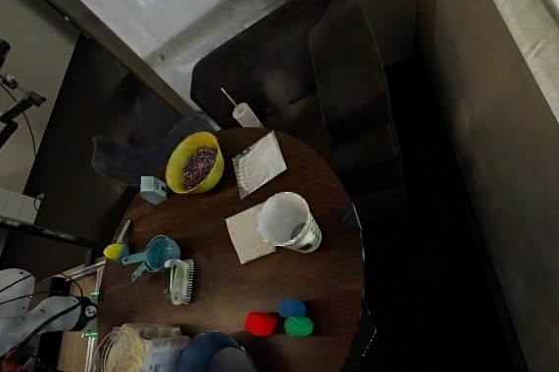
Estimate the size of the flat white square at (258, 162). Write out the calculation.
Physical span: about 12.5 cm
Opposite edges: (236, 178), (279, 149)
Apparent span = sqrt((279 - 236)^2 + (178 - 149)^2) = 52 px
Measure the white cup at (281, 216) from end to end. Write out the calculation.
Physical span: about 11.0 cm
Opposite edges: (272, 196), (298, 251)
Apparent span = sqrt((298 - 272)^2 + (251 - 196)^2) = 61 px
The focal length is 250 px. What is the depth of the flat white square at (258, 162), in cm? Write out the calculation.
Distance = focal length * physical span / apparent span = 250 * 12.5 / 52 = 60.1 cm
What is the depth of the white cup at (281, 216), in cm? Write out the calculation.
Distance = focal length * physical span / apparent span = 250 * 11.0 / 61 = 45.1 cm
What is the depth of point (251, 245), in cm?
55.5
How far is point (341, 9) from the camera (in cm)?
109.4
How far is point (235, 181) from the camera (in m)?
0.64
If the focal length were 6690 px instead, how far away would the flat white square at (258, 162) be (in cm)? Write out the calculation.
Distance = focal length * physical span / apparent span = 6690 * 12.5 / 52 = 1608.2 cm
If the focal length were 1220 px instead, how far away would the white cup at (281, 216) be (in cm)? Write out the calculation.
Distance = focal length * physical span / apparent span = 1220 * 11.0 / 61 = 220.0 cm
